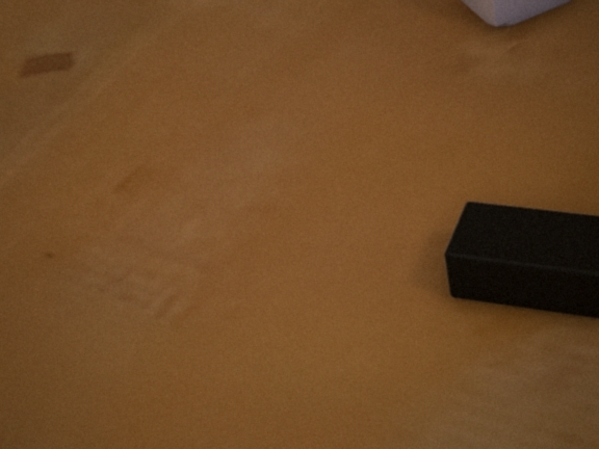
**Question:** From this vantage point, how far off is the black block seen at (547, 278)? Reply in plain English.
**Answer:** From the viewpoint of this photo, the black block seen at (547, 278) is 396 mm away.

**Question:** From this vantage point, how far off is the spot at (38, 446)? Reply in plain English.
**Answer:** From the viewpoint of this photo, the spot at (38, 446) is 403 mm away.

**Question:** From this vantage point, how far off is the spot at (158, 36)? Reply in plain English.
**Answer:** From the viewpoint of this photo, the spot at (158, 36) is 566 mm away.

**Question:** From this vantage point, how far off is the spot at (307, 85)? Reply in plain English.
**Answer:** From the viewpoint of this photo, the spot at (307, 85) is 519 mm away.

